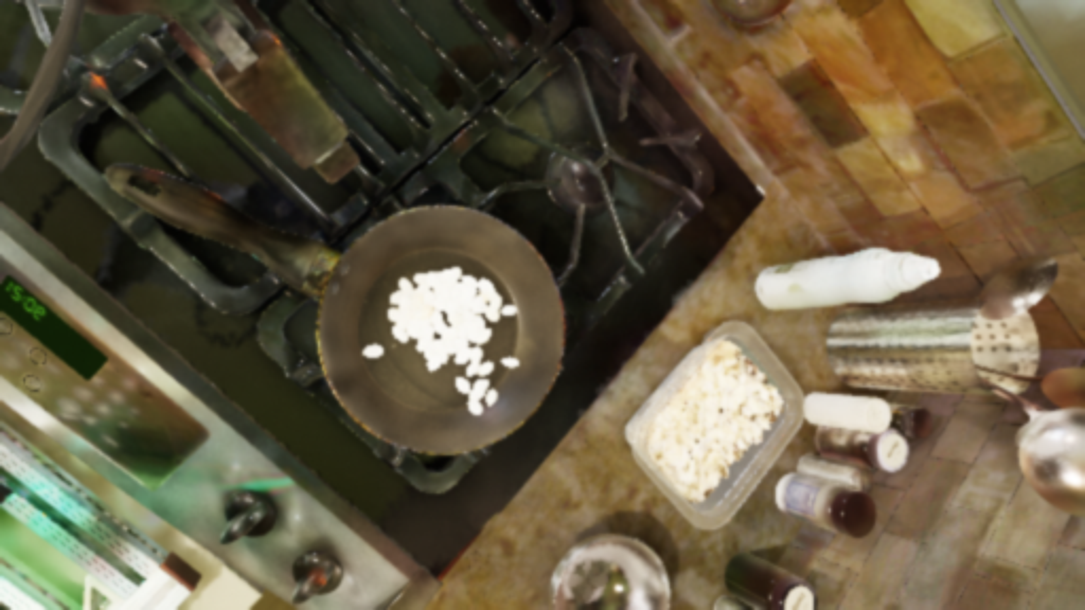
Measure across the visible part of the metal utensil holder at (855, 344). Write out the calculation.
Real span ~ 9.6 cm
Edges: (932, 300), (932, 391)
Span in pixels = 391 - 300 = 91 px
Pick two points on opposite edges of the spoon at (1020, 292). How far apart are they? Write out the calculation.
Real span ~ 4.4 cm
Edges: (1002, 269), (1031, 306)
Span in pixels = sqrt((1031 - 1002)**2 + (306 - 269)**2) = 47 px
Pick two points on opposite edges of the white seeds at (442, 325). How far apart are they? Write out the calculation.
Real span ~ 8.6 cm
Edges: (437, 368), (449, 269)
Span in pixels = sqrt((449 - 437)**2 + (368 - 269)**2) = 100 px
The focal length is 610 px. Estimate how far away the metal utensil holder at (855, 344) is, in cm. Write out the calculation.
Distance = focal length * real span / span in pixels = 610 * 9.6 / 91 = 64.4 cm
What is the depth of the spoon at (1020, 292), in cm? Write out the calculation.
Distance = focal length * real span / span in pixels = 610 * 4.4 / 47 = 57.1 cm
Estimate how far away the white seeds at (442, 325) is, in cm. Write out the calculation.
Distance = focal length * real span / span in pixels = 610 * 8.6 / 100 = 52.5 cm
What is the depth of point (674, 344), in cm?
67.5
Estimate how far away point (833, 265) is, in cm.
61.1
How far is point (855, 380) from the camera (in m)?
0.731
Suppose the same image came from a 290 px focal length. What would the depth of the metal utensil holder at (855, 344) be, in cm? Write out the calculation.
Distance = focal length * real span / span in pixels = 290 * 9.6 / 91 = 30.6 cm
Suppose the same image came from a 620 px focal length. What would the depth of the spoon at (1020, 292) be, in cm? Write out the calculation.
Distance = focal length * real span / span in pixels = 620 * 4.4 / 47 = 58.0 cm
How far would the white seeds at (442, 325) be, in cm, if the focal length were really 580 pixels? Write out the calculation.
Distance = focal length * real span / span in pixels = 580 * 8.6 / 100 = 49.9 cm
